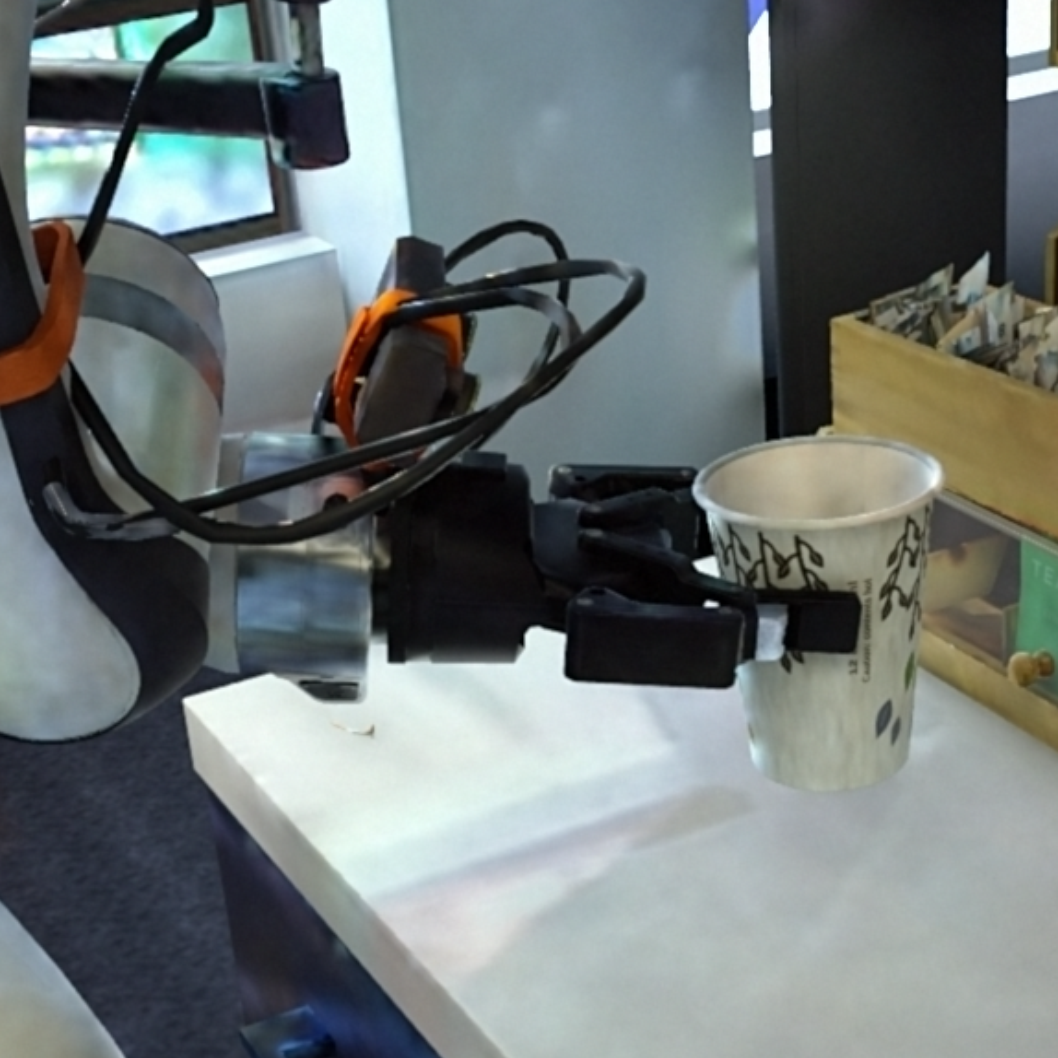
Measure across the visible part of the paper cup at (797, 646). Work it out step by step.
Actual size ≈ 13.2 cm
Opposite edges: (779, 783), (825, 435)
Size in pixels = √((825 - 779)² + (783 - 435)²) = 351 px
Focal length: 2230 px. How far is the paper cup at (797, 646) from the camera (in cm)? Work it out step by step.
Depth = focal length · actual size / size in pixels = 2230 · 13.2 / 351 = 83.9 cm
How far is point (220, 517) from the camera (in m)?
0.774
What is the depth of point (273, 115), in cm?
94.4
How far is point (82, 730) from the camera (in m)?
0.687
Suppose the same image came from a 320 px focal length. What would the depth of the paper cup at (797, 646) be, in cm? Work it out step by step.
Depth = focal length · actual size / size in pixels = 320 · 13.2 / 351 = 12.0 cm
